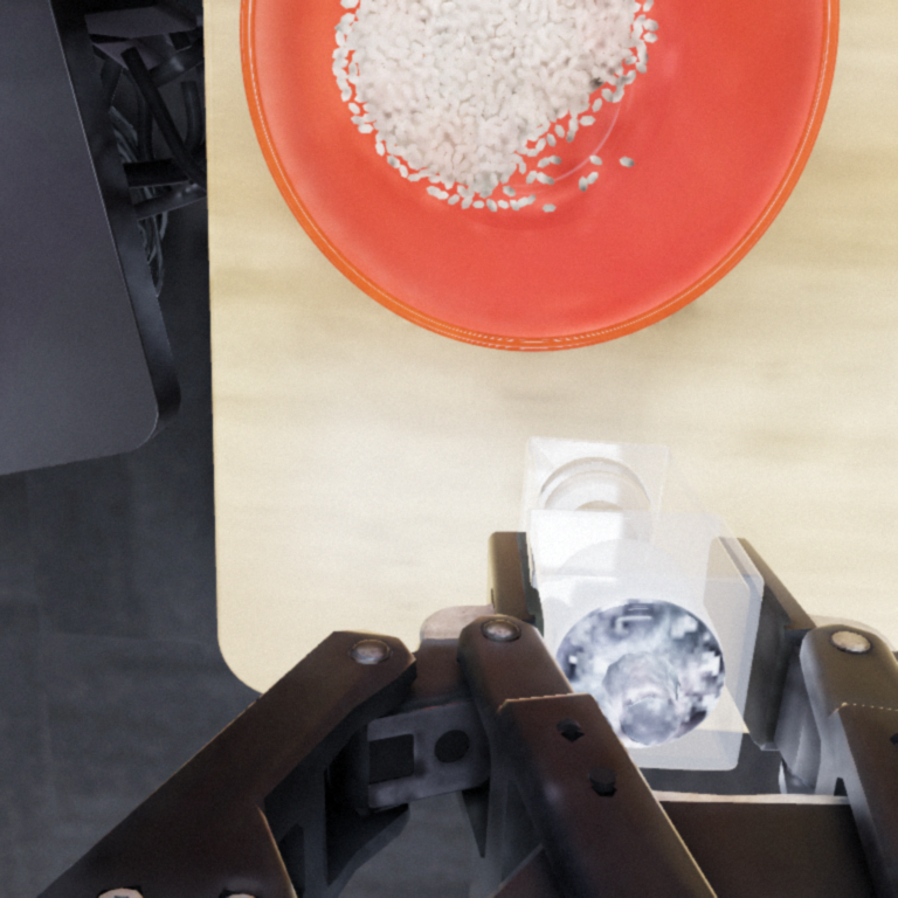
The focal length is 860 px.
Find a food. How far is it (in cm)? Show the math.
Position in the image: (551, 60)
Opposite edges: (521, 59), (589, 96)
Size in pixels = sqrt((589 - 521)^2 + (96 - 59)^2) = 77 px
Real size: about 1.9 cm
Distance from the camera = focal length * real size / size in pixels = 860 * 1.9 / 77 = 21.2 cm
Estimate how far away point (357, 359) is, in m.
0.232
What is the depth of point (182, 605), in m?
1.149
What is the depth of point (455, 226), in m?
0.206
